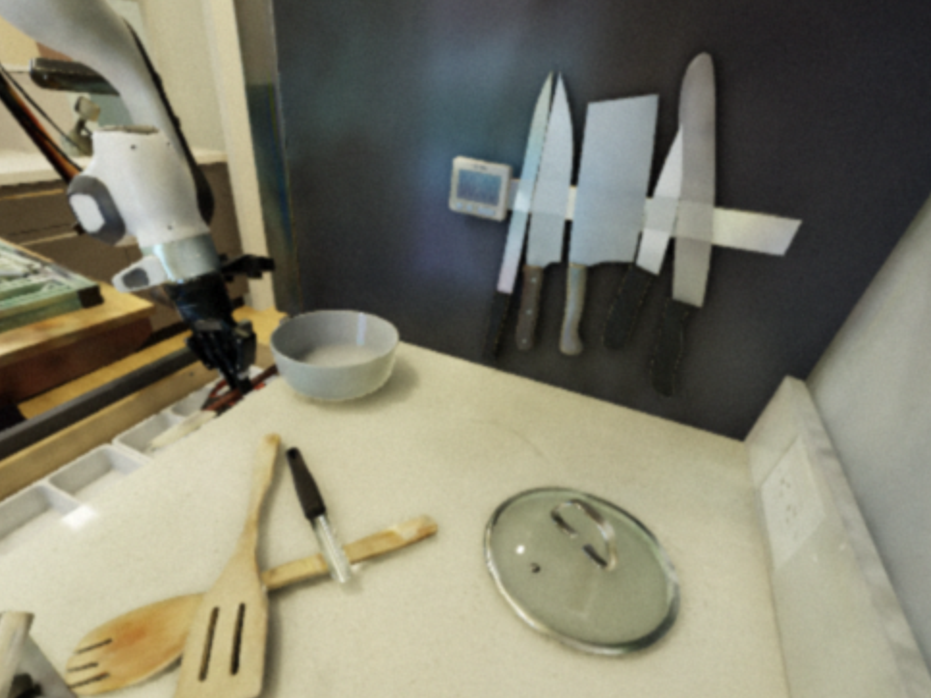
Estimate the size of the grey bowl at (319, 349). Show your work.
True size ≈ 15.7 cm
Edges: (273, 355), (395, 355)
Apparent size = 395 - 273 = 122 px
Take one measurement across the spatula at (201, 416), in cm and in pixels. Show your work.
True size ≈ 14.3 cm
Edges: (151, 447), (240, 393)
Apparent size = sqrt((240 - 151)^2 + (447 - 393)^2) = 104 px
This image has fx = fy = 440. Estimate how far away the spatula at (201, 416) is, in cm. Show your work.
Distance from the camera = focal length * true size / apparent size = 440 * 14.3 / 104 = 60.5 cm
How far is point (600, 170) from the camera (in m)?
0.507
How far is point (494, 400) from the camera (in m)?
0.642
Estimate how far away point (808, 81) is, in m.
0.412
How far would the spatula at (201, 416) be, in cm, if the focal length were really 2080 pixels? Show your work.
Distance from the camera = focal length * true size / apparent size = 2080 * 14.3 / 104 = 286.0 cm
